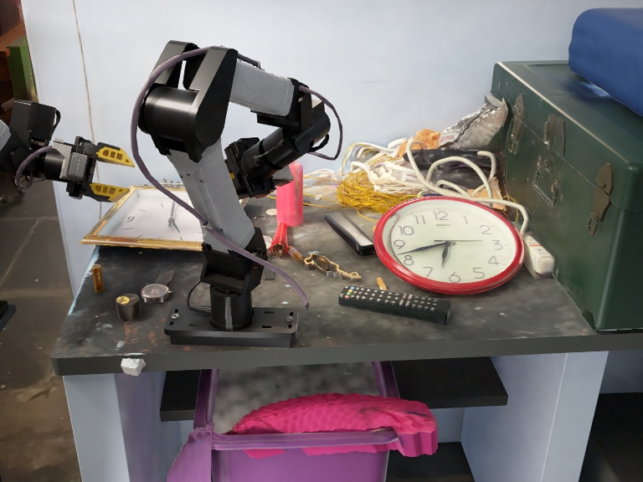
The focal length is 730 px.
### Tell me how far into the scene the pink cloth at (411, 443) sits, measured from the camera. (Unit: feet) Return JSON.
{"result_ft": 3.8}

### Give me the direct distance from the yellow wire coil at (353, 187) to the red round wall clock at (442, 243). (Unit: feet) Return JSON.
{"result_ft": 1.1}

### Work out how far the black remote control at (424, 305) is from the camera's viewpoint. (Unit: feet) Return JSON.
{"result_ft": 3.8}

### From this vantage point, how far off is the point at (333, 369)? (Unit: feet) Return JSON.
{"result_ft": 4.4}

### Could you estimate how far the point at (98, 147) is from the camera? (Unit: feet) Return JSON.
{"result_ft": 4.1}

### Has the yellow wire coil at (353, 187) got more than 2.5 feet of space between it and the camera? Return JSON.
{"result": true}

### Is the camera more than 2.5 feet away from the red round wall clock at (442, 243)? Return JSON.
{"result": true}

